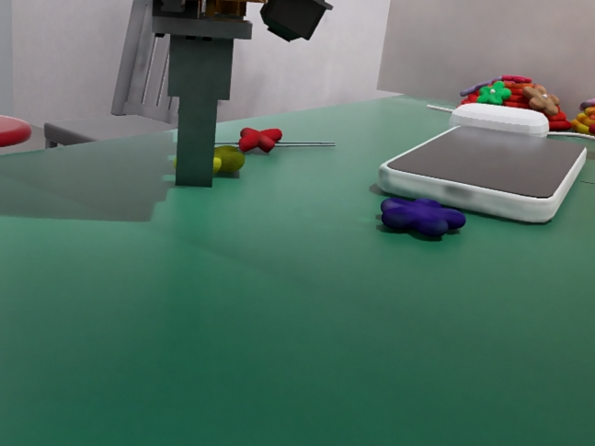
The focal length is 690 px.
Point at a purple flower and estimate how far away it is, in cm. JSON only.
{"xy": [424, 209], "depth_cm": 26.2}
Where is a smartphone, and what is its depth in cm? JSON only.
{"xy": [456, 172], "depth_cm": 30.7}
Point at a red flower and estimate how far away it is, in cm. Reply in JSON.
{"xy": [247, 137], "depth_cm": 36.2}
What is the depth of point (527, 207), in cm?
27.7
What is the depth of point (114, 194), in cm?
27.7
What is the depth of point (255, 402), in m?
0.144
